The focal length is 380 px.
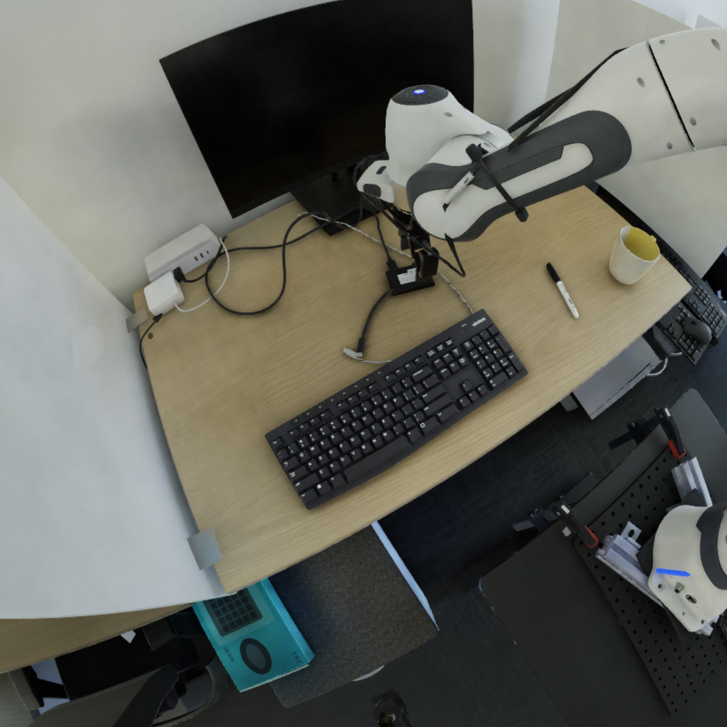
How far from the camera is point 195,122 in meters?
0.52

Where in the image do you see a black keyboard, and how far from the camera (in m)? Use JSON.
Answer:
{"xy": [442, 376], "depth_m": 0.615}

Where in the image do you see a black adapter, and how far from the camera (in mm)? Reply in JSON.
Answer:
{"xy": [394, 279], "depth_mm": 731}

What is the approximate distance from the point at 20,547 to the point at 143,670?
0.61 metres

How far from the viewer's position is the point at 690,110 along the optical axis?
17.7 cm

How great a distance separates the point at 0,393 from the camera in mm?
300

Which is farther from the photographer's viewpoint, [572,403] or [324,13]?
[572,403]

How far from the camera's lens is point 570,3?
2.037ft

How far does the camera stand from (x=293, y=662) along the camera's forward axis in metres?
0.56

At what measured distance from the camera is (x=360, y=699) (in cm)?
94.2

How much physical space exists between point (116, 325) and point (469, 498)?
117.8 cm

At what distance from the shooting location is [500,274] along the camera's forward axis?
0.73 metres

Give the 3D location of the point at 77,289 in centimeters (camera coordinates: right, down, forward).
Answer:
(-56.3, -15.4, 60.7)

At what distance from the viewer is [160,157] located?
65.7 cm

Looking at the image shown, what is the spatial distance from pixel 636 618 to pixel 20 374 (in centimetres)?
97.7

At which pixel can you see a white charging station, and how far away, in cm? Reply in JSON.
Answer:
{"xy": [174, 252], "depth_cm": 79.8}

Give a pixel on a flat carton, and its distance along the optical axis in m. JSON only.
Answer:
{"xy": [234, 630], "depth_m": 0.598}

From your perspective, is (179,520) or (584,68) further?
(584,68)

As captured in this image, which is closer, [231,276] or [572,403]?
[231,276]

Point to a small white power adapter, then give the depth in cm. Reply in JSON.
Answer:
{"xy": [163, 289], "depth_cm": 77.7}

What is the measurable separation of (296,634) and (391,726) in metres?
0.42

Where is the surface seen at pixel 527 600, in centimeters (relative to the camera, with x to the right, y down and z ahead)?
(25.9, 36.4, 48.2)
